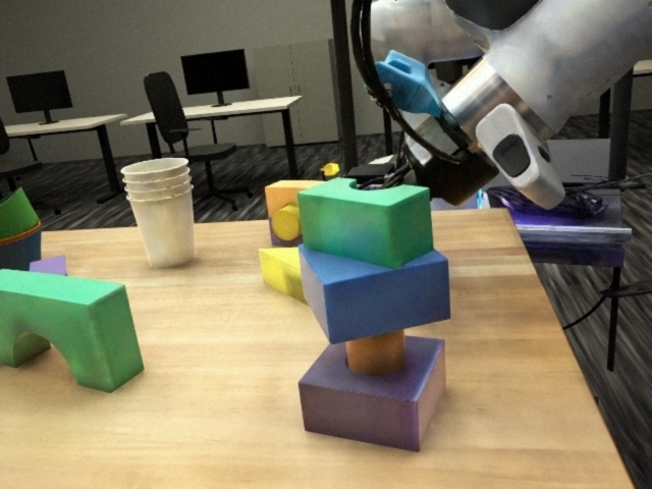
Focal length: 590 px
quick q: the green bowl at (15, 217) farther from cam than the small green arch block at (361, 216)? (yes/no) Yes
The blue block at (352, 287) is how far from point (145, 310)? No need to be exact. 0.34 metres
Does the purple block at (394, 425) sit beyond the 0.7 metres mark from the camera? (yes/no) No
